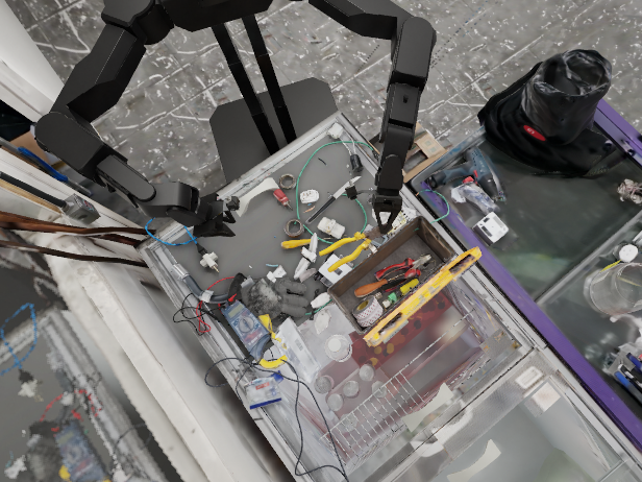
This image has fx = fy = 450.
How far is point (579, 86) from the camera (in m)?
1.328
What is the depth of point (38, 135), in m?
1.000
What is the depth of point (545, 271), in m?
1.374
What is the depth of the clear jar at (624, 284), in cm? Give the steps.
Actual size ≈ 14.0 cm
Edges: (617, 262), (633, 311)
Apparent size = √((633 - 617)² + (311 - 262)²) = 52 px
Depth = focal length · actual size / apparent size = 450 · 14.0 / 52 = 121.2 cm
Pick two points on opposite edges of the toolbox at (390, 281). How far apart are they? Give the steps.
Actual size ≈ 34.5 cm
Edges: (347, 320), (442, 236)
Apparent size = √((442 - 347)² + (320 - 236)²) = 127 px
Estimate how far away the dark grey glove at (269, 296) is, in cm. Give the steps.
Actual size ≈ 22.6 cm
Edges: (228, 292), (308, 301)
Apparent size = √((308 - 228)² + (301 - 292)²) = 81 px
Depth = focal length · actual size / apparent size = 450 · 22.6 / 81 = 125.6 cm
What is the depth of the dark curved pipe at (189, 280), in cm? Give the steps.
Actual size ≈ 18.9 cm
Edges: (170, 269), (224, 302)
Apparent size = √((224 - 170)² + (302 - 269)²) = 63 px
Depth = focal length · actual size / apparent size = 450 · 18.9 / 63 = 135.0 cm
